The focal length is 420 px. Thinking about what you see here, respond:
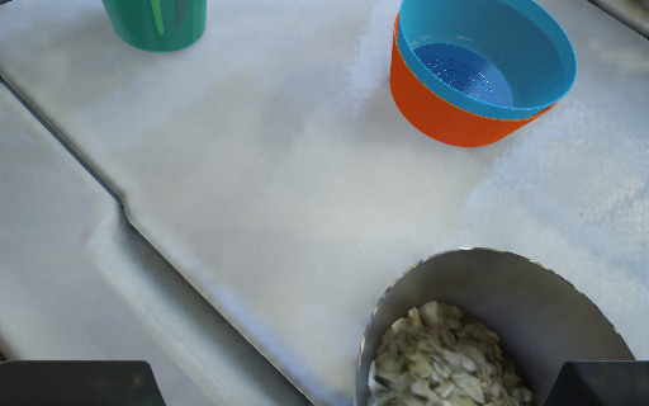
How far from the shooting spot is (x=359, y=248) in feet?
0.808

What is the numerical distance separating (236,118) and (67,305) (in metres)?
0.143

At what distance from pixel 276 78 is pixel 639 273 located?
274 mm

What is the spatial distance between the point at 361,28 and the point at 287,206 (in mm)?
175

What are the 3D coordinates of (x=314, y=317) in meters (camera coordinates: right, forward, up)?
(-0.005, 0.222, -0.061)

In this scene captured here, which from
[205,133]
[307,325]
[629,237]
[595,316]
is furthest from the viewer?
[629,237]

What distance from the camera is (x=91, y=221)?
0.736ft

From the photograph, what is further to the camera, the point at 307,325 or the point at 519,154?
the point at 519,154

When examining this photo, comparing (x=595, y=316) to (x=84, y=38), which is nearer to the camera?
(x=595, y=316)

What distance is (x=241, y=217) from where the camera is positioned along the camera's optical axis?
0.792 feet

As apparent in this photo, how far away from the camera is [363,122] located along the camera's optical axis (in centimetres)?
29.2

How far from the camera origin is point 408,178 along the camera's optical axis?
27.7cm

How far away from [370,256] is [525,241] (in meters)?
0.105

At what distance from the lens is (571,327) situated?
0.194m

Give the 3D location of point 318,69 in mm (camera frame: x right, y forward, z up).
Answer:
(-4, 308, 98)

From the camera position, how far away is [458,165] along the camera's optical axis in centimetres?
28.9

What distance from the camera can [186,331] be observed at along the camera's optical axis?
8.45 inches
